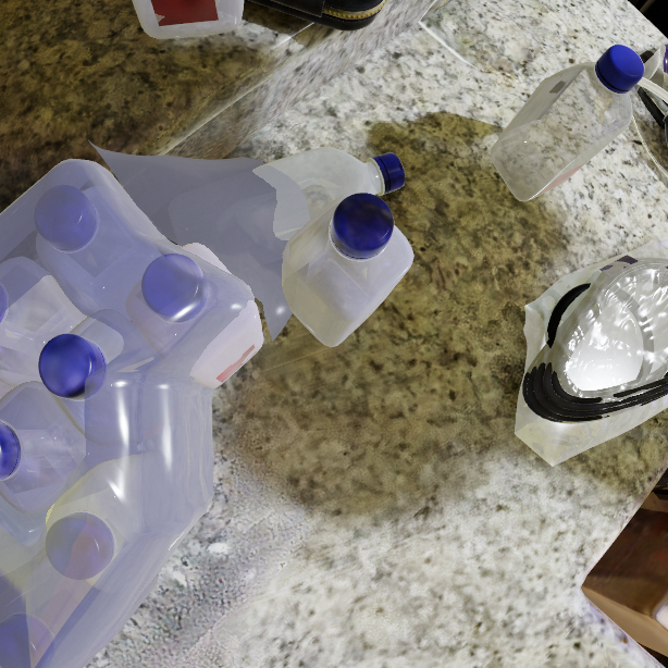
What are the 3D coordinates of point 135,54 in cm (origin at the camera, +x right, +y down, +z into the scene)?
(-14.1, -18.7, 33.6)

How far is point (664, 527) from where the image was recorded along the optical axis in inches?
23.11

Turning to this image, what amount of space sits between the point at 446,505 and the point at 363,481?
6.9 centimetres

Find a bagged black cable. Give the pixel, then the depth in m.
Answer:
[595, 392], 0.414 m

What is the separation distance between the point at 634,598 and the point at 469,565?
0.283m

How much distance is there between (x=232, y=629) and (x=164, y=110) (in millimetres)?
377

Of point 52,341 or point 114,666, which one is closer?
point 52,341

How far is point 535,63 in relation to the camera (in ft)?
1.640

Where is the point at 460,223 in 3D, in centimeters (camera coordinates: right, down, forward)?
(10.8, -9.3, 46.2)

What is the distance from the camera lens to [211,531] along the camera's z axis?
40.4 centimetres

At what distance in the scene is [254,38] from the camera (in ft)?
1.136

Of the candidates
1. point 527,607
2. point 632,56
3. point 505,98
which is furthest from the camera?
point 505,98

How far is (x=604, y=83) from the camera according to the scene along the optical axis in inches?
12.33

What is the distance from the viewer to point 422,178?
0.465 meters

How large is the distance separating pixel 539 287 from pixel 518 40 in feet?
0.881

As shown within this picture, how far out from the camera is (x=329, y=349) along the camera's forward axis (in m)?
0.435

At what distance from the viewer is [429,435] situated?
0.431 meters

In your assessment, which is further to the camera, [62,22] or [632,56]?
[62,22]
